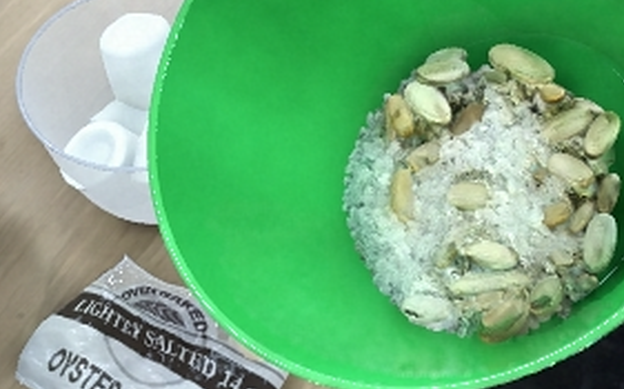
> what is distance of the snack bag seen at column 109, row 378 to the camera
580 millimeters.
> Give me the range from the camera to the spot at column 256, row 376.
Looks like 579 millimeters.
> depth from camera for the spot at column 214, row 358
577 millimeters, roughly.
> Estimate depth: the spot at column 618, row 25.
It's roughly 429 millimeters from the lens.
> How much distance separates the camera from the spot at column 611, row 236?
Somewhere near 406 millimeters.
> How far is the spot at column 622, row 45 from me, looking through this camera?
I'd say 431 millimeters.
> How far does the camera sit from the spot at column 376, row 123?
455 millimeters from the camera.
